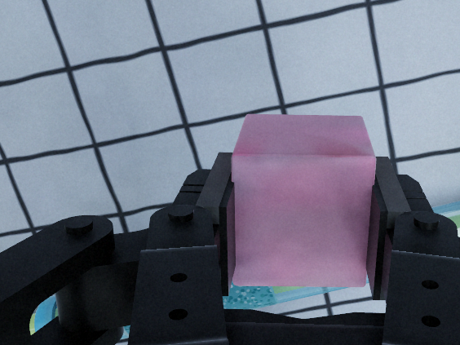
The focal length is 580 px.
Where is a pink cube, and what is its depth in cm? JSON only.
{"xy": [307, 203], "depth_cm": 13.5}
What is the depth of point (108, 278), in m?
0.107
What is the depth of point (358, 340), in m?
0.081
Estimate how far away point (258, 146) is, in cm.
13.6
